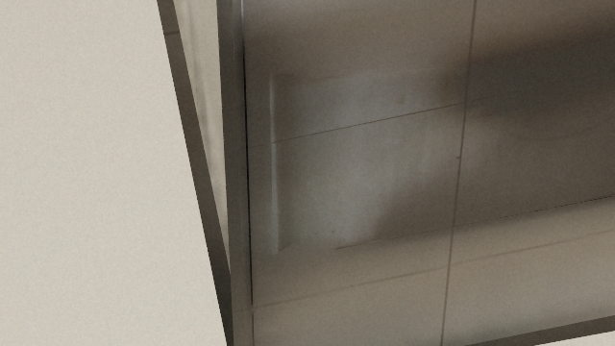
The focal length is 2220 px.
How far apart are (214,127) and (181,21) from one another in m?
0.305

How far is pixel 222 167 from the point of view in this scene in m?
2.353

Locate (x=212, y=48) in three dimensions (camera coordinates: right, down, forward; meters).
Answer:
(-0.094, -0.123, 2.188)

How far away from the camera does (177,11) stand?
267.3 cm

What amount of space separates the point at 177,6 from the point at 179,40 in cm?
5.0

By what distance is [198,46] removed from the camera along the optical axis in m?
2.399

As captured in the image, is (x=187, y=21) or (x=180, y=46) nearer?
(x=187, y=21)

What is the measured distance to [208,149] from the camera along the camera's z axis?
2.545 m

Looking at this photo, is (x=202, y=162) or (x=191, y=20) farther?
(x=202, y=162)

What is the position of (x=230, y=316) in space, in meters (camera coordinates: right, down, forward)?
(-0.088, 0.163, 2.509)

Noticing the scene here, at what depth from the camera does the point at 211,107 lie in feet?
7.719

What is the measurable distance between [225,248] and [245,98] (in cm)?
65.9

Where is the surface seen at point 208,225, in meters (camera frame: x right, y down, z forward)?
(-0.115, 0.061, 2.566)

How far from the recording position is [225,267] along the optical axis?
253.9cm

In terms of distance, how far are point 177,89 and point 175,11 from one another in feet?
0.369

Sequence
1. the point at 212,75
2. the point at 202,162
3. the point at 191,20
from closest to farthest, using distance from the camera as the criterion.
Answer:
the point at 212,75
the point at 191,20
the point at 202,162

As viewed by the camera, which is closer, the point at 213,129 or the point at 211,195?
the point at 213,129

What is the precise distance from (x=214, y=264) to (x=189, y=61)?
0.245m

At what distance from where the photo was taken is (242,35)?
1.822 meters

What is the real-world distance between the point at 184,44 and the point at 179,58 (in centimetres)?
2.6

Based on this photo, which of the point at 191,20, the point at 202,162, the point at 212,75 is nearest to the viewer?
the point at 212,75

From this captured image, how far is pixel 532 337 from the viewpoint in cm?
250.0

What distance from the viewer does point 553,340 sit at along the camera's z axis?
2.498 metres
